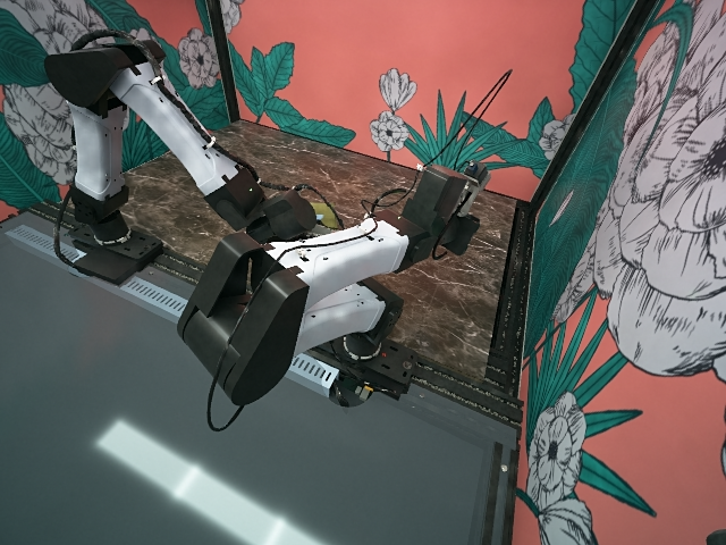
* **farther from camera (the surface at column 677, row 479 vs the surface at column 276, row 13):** surface at column 276, row 13
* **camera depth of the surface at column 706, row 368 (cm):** 24
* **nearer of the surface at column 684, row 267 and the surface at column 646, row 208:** surface at column 684, row 267
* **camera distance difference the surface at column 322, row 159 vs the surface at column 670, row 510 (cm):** 90
